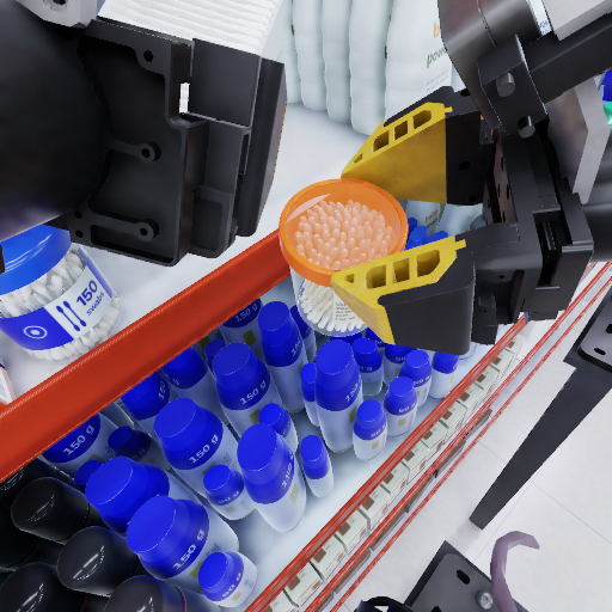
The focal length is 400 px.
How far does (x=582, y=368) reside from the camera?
412 millimetres

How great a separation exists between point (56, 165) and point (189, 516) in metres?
0.345

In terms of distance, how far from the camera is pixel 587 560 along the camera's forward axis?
102.9 cm

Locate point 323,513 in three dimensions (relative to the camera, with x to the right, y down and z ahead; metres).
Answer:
(0.021, 0.253, 0.490)

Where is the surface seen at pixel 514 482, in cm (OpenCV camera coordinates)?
(42.4, 35.8, 81.7)

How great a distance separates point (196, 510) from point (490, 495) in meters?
0.810

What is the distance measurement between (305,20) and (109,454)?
20.89 inches

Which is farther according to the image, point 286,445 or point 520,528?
point 520,528

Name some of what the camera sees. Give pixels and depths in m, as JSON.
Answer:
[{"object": "small powder bottle", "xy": [233, 580], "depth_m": 0.383}]

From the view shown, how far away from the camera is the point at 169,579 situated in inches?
14.21

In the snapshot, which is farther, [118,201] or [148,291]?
[148,291]

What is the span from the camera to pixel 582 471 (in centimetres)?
116.3

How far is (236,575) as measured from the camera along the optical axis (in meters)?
0.385

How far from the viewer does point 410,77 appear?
34.1 centimetres

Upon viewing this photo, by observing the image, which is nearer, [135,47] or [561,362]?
[135,47]

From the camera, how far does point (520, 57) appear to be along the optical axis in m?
0.109

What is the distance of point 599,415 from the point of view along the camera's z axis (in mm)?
1261

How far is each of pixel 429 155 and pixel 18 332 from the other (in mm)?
258
